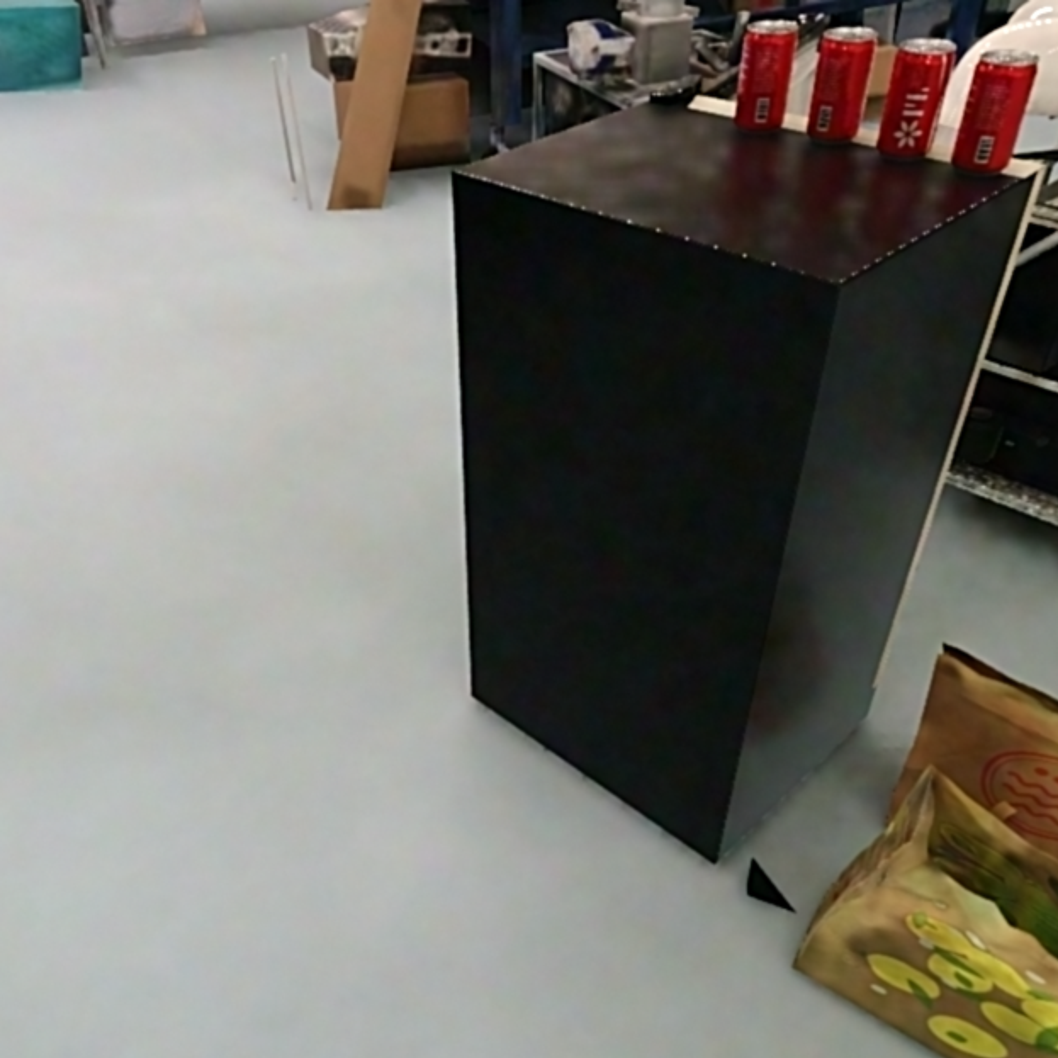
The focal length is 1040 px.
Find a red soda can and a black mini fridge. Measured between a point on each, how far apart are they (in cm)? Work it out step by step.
Red soda can: at (843, 124), depth: about 112.0 cm
Black mini fridge: at (669, 583), depth: about 119.8 cm
Difference in the image plane: about 51.6 cm
Depth difference = 119.8 - 112.0 = 7.8 cm
Straight-line distance = sqrt(difference in the image plane^2 + depth difference^2) = sqrt(51.6^2 + 7.8^2) = 52.2 cm
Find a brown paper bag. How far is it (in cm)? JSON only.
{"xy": [985, 933], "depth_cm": 106.4}
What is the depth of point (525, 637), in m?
1.469
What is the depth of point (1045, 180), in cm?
180.6
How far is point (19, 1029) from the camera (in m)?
1.283
